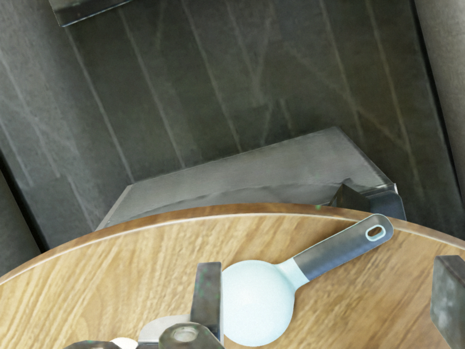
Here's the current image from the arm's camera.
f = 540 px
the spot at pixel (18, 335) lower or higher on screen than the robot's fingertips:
lower
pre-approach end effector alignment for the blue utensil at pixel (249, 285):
left by 1.3 cm, down by 9.5 cm
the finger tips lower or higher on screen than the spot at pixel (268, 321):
higher
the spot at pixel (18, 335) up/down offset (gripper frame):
down by 15.2 cm
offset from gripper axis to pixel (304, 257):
right by 2.7 cm, down by 8.3 cm
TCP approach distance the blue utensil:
18.5 cm
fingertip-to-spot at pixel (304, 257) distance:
22.2 cm
